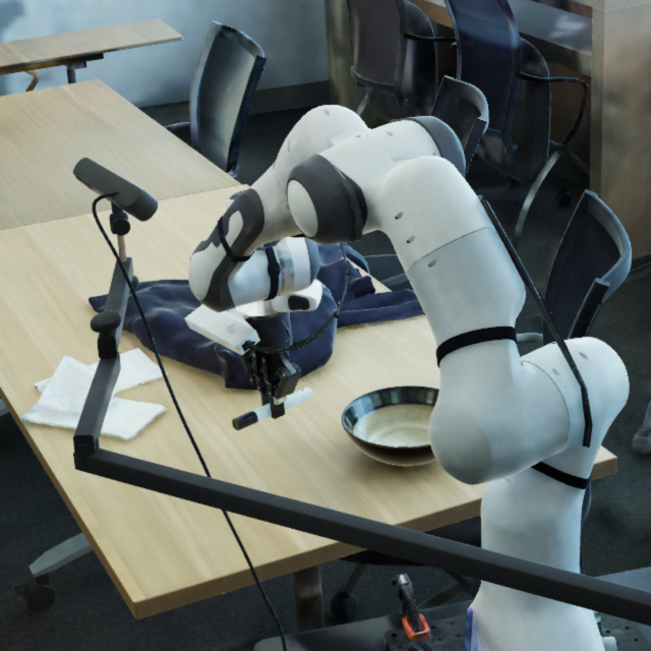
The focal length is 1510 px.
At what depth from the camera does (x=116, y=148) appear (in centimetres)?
381.4

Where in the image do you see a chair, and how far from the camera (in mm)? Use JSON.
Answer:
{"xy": [571, 285], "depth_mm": 2745}

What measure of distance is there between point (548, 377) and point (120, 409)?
41.57 inches

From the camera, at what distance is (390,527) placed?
1.337m

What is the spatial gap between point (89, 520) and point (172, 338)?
0.535 meters

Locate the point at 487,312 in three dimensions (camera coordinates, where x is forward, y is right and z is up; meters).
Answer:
(1.592, 0.171, 0.013)

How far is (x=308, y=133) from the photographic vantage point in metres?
1.781

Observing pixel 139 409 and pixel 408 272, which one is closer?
pixel 408 272

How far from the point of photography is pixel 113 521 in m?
2.184

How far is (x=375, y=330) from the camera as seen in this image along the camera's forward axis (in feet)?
8.958

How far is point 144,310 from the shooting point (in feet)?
9.065

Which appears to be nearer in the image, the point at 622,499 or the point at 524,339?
the point at 524,339

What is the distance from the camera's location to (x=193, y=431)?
7.932 feet

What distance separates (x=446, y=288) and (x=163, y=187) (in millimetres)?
1995

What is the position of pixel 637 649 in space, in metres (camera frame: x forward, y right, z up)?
(1.838, 0.380, -0.394)

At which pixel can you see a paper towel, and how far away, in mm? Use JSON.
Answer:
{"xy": [133, 420], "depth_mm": 2439}

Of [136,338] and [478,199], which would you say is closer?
[478,199]

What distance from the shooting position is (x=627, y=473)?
11.973 feet

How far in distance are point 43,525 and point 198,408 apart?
4.052 ft
